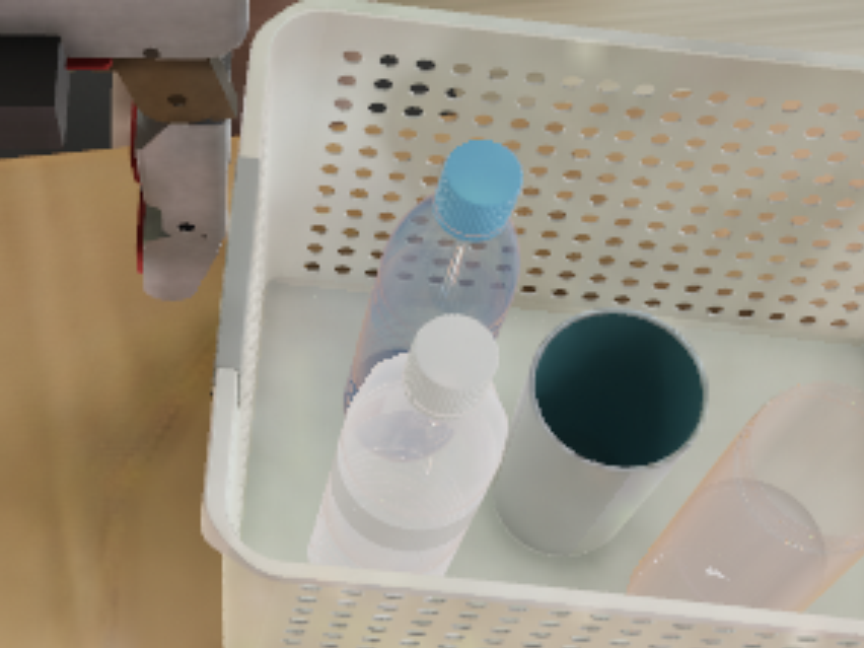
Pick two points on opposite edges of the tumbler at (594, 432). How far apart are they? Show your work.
Physical size ~ 7.6 cm
Opposite edges: (526, 376), (657, 485)
Size in pixels = sqrt((657 - 526)**2 + (485 - 376)**2) = 170 px
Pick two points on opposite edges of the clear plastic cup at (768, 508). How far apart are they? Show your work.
Physical size ~ 6.8 cm
Opposite edges: (712, 465), (848, 571)
Size in pixels = sqrt((848 - 712)**2 + (571 - 465)**2) = 172 px
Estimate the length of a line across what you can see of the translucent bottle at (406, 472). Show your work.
Physical size ~ 6.4 cm
Opposite edges: (334, 451), (483, 495)
Size in pixels = sqrt((483 - 334)**2 + (495 - 451)**2) = 155 px
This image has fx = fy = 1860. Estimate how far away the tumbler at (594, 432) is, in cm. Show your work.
Distance from the camera = focal length * physical size / size in pixels = 1860 * 7.6 / 170 = 83.2 cm
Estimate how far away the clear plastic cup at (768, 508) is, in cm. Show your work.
Distance from the camera = focal length * physical size / size in pixels = 1860 * 6.8 / 172 = 73.5 cm
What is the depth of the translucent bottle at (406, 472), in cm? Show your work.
Distance from the camera = focal length * physical size / size in pixels = 1860 * 6.4 / 155 = 76.8 cm
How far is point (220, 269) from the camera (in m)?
0.96
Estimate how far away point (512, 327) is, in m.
0.95
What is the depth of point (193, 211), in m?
0.61
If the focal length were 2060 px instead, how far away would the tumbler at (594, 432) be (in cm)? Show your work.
Distance from the camera = focal length * physical size / size in pixels = 2060 * 7.6 / 170 = 92.1 cm
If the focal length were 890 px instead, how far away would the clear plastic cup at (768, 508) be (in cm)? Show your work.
Distance from the camera = focal length * physical size / size in pixels = 890 * 6.8 / 172 = 35.2 cm
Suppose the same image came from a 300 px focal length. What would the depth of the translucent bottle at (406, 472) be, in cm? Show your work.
Distance from the camera = focal length * physical size / size in pixels = 300 * 6.4 / 155 = 12.4 cm
